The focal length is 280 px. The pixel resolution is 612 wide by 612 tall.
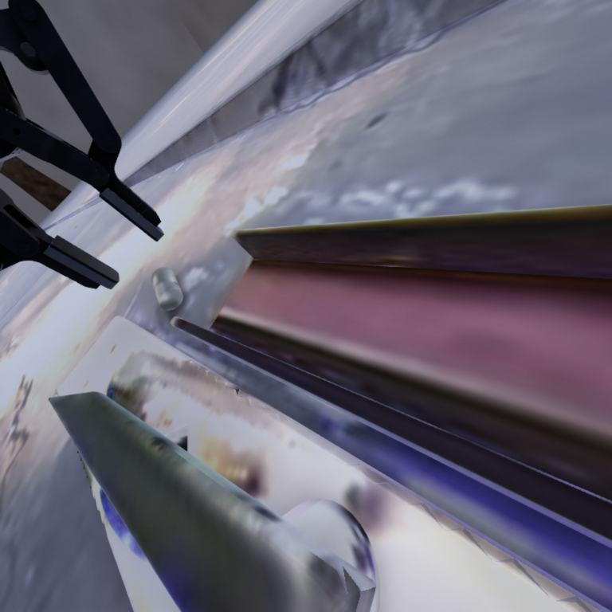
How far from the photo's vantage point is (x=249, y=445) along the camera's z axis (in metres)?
0.081

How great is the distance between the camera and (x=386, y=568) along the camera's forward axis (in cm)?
5.1

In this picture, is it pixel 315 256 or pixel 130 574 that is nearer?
pixel 130 574

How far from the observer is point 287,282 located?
12.9 centimetres

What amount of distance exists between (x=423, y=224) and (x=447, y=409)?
48 millimetres

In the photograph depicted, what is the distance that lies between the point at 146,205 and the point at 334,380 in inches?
6.23

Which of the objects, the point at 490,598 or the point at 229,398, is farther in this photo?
the point at 229,398

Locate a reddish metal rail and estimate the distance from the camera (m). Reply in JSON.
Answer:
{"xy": [530, 324], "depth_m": 0.067}

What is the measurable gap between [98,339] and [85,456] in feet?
0.507

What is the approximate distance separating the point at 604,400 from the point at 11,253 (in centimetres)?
23.7

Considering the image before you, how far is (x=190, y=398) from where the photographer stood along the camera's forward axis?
4.21 inches

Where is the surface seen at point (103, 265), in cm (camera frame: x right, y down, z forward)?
(-13.1, -2.6, 18.3)

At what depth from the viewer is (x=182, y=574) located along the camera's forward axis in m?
0.040

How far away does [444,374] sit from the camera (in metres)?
0.072

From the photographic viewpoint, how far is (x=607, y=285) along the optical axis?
0.063 metres

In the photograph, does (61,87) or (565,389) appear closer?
(565,389)

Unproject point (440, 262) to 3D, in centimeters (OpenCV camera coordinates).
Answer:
(4.1, -1.3, 8.6)

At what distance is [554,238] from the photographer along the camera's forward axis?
0.062m
